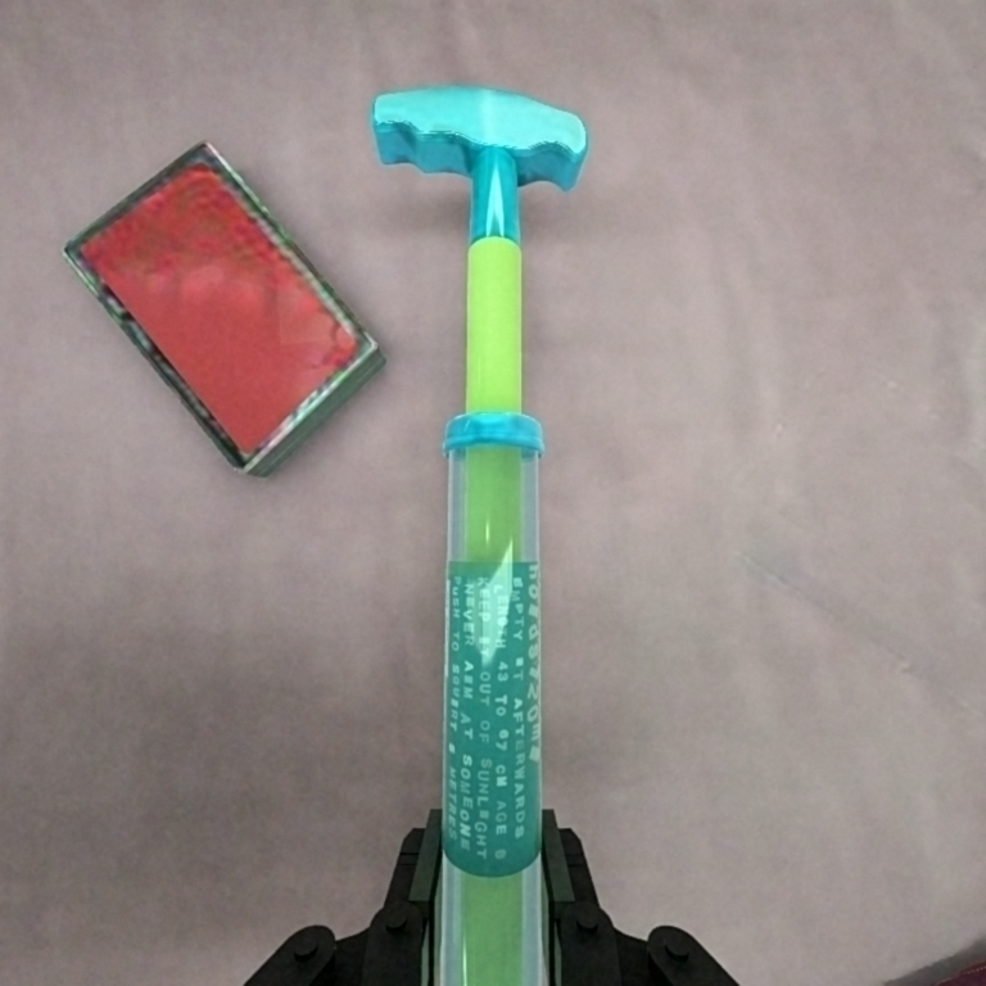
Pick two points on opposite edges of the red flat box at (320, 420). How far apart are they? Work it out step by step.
Real size ≈ 7.7 cm
Endpoints: (262, 477), (386, 356)
Size in the image = √((386 - 262)² + (477 - 356)²) = 173 px
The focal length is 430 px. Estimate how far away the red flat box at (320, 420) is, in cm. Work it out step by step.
Depth = focal length · real size / size in the image = 430 · 7.7 / 173 = 19.1 cm
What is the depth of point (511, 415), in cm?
12.4
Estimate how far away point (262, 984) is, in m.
0.086
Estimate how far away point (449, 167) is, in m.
0.152
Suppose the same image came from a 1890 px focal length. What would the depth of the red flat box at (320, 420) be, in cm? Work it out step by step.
Depth = focal length · real size / size in the image = 1890 · 7.7 / 173 = 84.1 cm
